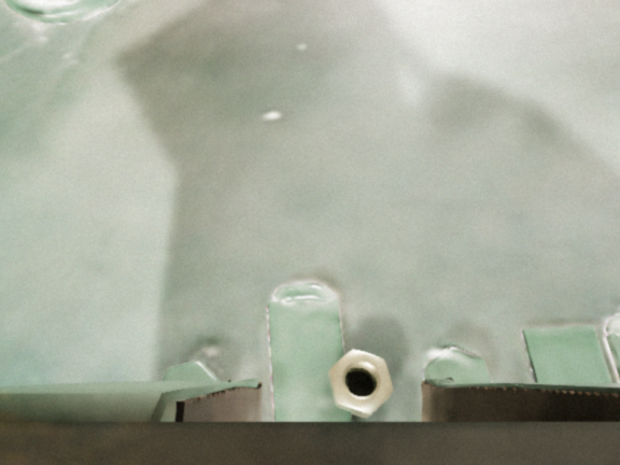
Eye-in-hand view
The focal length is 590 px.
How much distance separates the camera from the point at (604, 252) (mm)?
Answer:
Approximately 184 millimetres
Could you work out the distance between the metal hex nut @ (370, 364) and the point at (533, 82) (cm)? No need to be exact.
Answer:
Approximately 12 centimetres
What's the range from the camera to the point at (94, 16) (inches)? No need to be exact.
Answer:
Approximately 9 inches
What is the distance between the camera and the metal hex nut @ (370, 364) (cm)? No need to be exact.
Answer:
Approximately 16 centimetres
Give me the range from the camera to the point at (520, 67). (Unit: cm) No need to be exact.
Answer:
Approximately 22 centimetres
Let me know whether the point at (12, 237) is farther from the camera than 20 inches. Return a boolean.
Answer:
False
